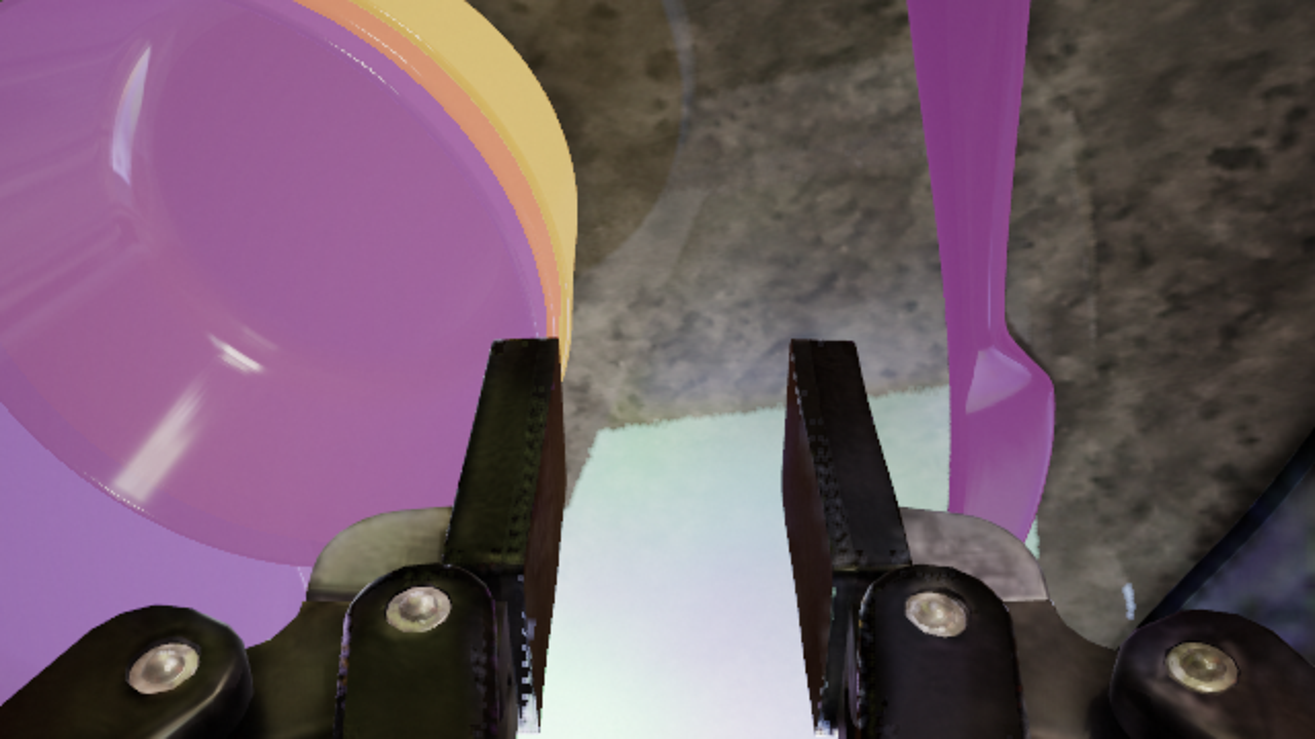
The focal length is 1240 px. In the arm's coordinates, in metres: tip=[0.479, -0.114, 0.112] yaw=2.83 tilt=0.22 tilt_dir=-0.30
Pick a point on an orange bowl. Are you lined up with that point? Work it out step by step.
Orange bowl: at (463, 109)
Going straight down, the gripper lands at: (803, 55)
Gap right in the picture ≈ -0.047 m
Gap up in the picture ≈ 0.007 m (as if seen from straight overhead; perspective puts the point's pixel below the landing spot)
Picture right, in the arm's axes = (cos(yaw), sin(yaw)) = (cos(2.83), sin(2.83)) = (-0.952, 0.307)
Picture up, in the arm's axes = (-sin(yaw), cos(yaw)) = (-0.307, -0.952)
Move = gap right * picture right + gap up * picture up = -0.047 * (-0.952, 0.307) + 0.007 * (-0.307, -0.952) = (0.043, -0.021) m
Target = tip + move = (0.479, -0.114) + (0.043, -0.021) = (0.522, -0.135) m
Distance to move = sqrt(0.043^2 + (-0.021)^2) = 0.048 m
Lined up (within 0.02 m)? 0.048 >= 0.02, so no
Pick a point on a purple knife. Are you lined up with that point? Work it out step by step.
Purple knife: at (985, 458)
Going straight down, the gripper lands at: (803, 55)
Gap right in the picture ≈ 0.047 m
Gap up in the picture ≈ -0.087 m
Picture right, in the arm's axes = (cos(yaw), sin(yaw)) = (cos(2.83), sin(2.83)) = (-0.952, 0.307)
Picture up, in the arm's axes = (-sin(yaw), cos(yaw)) = (-0.307, -0.952)
Move = gap right * picture right + gap up * picture up = 0.047 * (-0.952, 0.307) + (-0.087) * (-0.307, -0.952) = (-0.018, 0.097) m
Target = tip + move = (0.479, -0.114) + (-0.018, 0.097) = (0.461, -0.017) m
Distance to move = sqrt((-0.018)^2 + 0.097^2) = 0.099 m
Lined up (within 0.02 m)? 0.099 >= 0.02, so no
